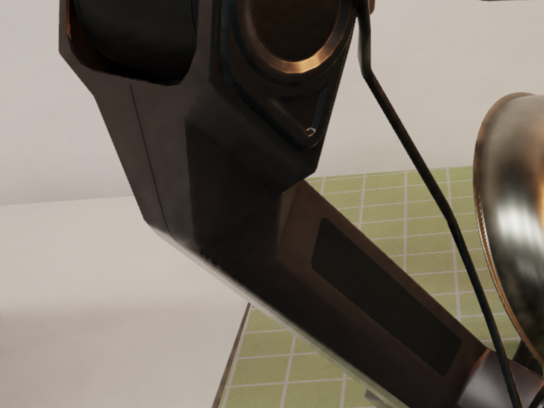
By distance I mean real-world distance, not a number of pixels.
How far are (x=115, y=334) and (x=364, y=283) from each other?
585 mm

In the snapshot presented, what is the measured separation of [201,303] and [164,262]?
0.108 metres

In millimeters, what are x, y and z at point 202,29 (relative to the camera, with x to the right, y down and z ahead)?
(-20, -52, 299)

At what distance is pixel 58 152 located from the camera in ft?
4.060

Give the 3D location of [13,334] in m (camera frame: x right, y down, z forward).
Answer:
(-0.248, 0.125, 0.985)

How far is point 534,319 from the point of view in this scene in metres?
0.612

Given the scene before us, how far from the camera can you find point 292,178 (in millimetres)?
340

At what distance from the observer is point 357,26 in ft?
3.616

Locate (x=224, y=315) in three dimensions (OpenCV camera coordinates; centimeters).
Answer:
(-4.4, 10.4, 95.1)

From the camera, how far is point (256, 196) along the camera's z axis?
1.141 ft

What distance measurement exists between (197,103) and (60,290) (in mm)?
775

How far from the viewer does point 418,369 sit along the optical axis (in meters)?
0.438

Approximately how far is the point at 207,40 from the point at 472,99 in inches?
33.68

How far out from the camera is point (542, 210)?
0.612 m

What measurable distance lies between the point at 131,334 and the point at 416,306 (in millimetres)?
559

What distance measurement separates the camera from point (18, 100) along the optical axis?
1.216m

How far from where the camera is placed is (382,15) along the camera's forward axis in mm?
1092
